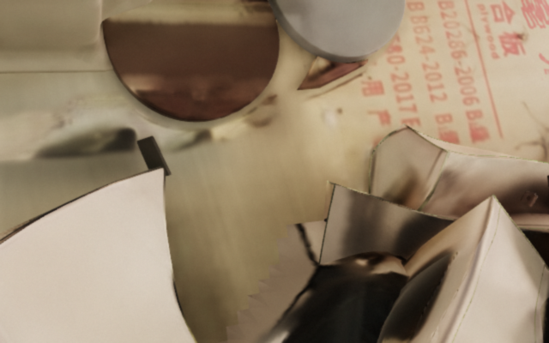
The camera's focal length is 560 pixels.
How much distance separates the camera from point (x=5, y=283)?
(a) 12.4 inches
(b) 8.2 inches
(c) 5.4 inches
a
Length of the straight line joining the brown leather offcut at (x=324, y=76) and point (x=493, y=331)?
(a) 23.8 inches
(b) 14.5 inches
b
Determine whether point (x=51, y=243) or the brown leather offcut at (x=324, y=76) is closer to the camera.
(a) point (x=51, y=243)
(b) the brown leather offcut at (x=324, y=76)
a
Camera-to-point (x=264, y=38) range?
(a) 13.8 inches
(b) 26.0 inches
b
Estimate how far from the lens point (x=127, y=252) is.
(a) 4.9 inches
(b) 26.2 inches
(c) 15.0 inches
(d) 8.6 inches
c
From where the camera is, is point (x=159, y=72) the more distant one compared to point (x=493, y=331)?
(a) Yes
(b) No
a
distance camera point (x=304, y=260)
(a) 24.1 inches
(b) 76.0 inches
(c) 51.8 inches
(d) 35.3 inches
a
